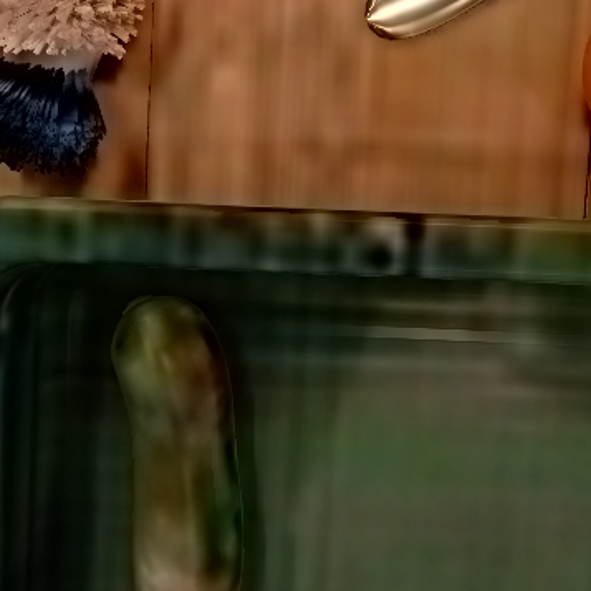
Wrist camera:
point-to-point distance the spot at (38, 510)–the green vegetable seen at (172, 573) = 2.3 inches
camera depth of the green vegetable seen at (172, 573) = 9.9 inches
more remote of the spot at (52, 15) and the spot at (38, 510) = The spot at (38, 510)
